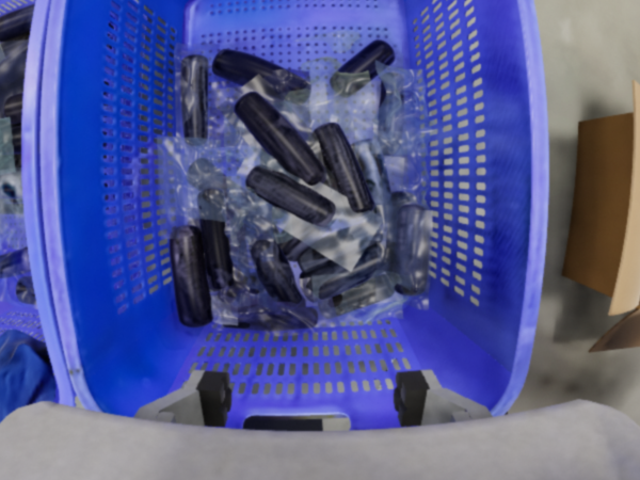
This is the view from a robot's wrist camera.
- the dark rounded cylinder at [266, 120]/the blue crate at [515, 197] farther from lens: the dark rounded cylinder
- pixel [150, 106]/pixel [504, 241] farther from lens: pixel [150, 106]
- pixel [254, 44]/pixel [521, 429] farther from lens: pixel [254, 44]
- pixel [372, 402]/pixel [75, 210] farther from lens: pixel [372, 402]
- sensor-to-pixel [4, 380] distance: 268 mm
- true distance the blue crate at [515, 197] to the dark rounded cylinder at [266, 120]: 307 mm
